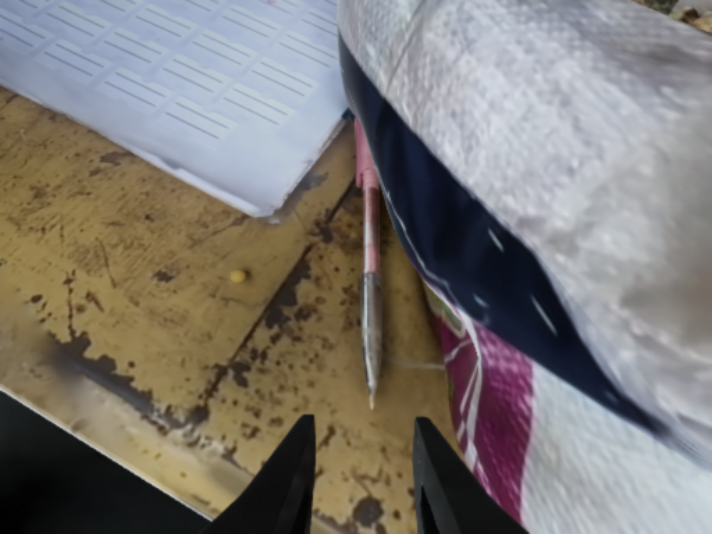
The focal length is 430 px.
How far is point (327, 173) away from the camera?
19.8 centimetres

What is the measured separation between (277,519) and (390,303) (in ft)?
0.368

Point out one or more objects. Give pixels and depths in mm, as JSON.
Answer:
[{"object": "pen", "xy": [367, 294], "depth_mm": 162}]

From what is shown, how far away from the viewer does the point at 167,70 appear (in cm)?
21.0

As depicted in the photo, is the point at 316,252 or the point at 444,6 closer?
the point at 444,6

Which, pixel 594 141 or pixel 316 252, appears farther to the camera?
pixel 316 252

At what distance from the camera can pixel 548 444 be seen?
0.367 ft

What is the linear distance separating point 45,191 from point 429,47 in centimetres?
16.2

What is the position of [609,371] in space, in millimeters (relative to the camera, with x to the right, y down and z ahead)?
(56, 23, 93)

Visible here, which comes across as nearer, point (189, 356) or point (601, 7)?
point (601, 7)

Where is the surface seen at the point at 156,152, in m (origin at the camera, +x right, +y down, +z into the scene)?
(-0.087, -0.050, 0.186)

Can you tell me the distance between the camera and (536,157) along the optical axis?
0.322 ft

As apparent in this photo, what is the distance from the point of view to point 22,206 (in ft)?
0.563

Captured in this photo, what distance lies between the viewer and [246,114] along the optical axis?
202 mm

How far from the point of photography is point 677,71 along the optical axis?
92mm

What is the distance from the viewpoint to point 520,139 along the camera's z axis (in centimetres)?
10.0

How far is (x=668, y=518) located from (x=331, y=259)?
12.8 cm

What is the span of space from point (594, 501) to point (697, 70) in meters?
0.103
